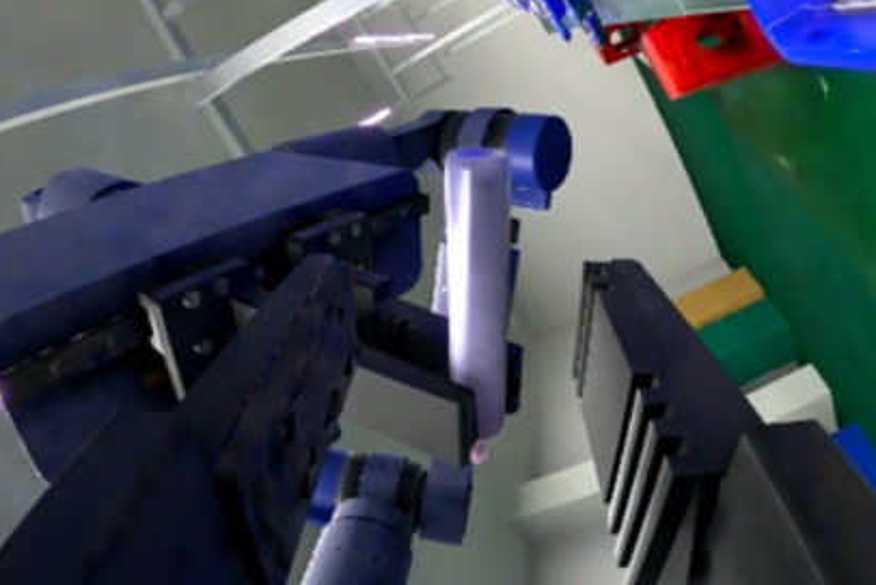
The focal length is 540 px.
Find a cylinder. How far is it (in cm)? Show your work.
Position in the image: (475, 324)
Edges: (448, 305), (507, 305)
Span in the image = 507 - 448 = 59 px
Actual span: about 1.0 cm
Depth = focal length * actual span / span in the image = 540 * 1.0 / 59 = 9.2 cm
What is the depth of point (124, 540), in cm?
2.1
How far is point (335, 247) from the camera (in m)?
0.145
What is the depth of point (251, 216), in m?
0.137
